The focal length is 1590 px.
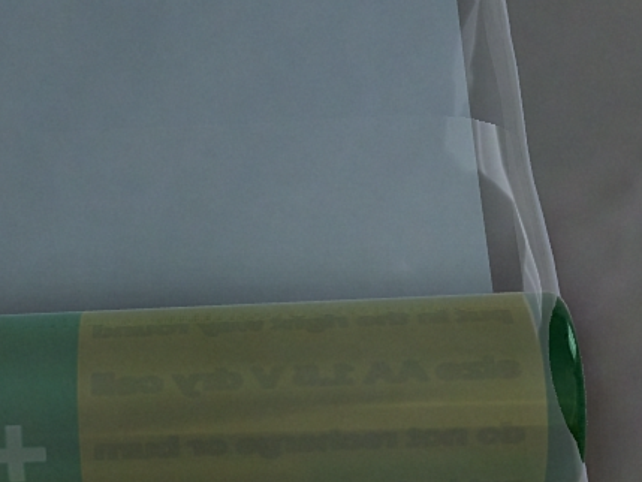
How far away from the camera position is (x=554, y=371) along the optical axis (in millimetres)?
102

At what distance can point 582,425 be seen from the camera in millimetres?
102

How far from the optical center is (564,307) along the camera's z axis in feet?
0.344

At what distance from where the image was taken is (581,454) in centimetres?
10.2

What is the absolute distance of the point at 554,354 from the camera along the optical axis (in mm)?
102
